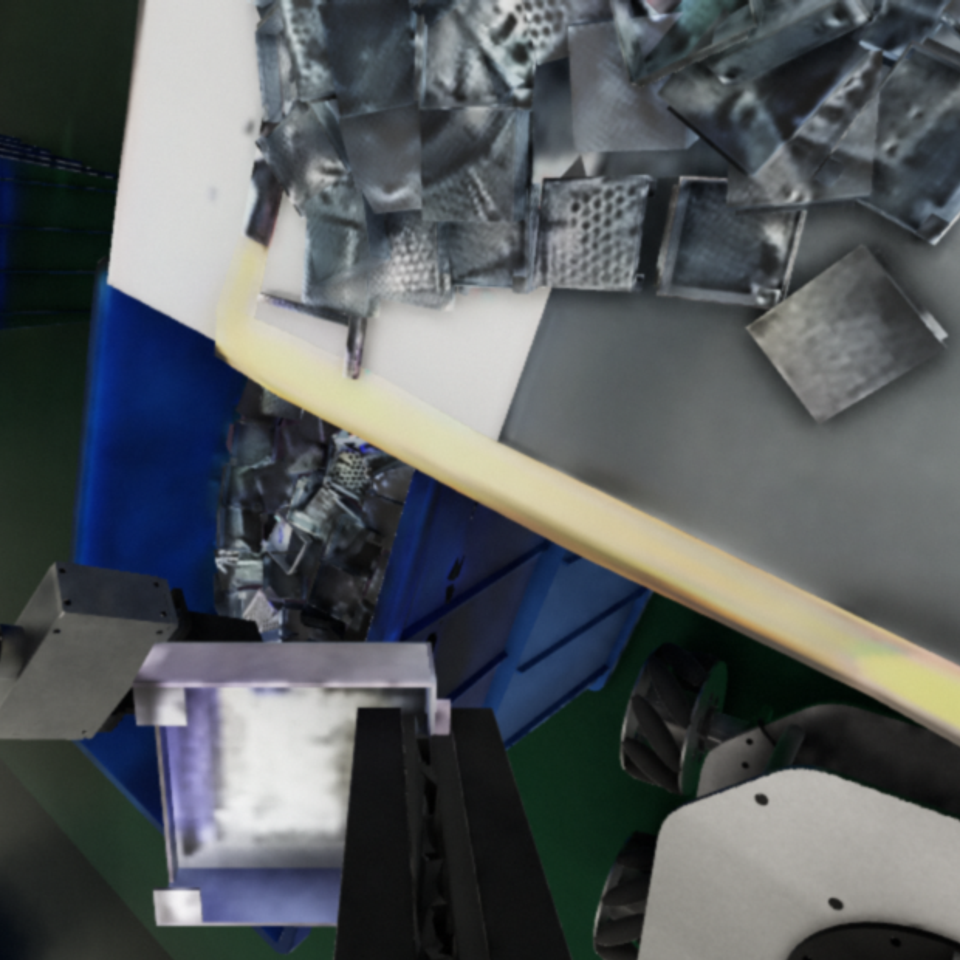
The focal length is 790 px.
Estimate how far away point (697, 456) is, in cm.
31.3
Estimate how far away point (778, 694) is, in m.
1.048
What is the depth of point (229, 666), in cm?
11.3
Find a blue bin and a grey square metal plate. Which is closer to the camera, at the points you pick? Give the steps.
Blue bin: at (34, 248), depth ≈ 158.0 cm
Grey square metal plate: at (855, 350), depth ≈ 26.3 cm
Depths: 26.3 < 158.0
Answer: grey square metal plate
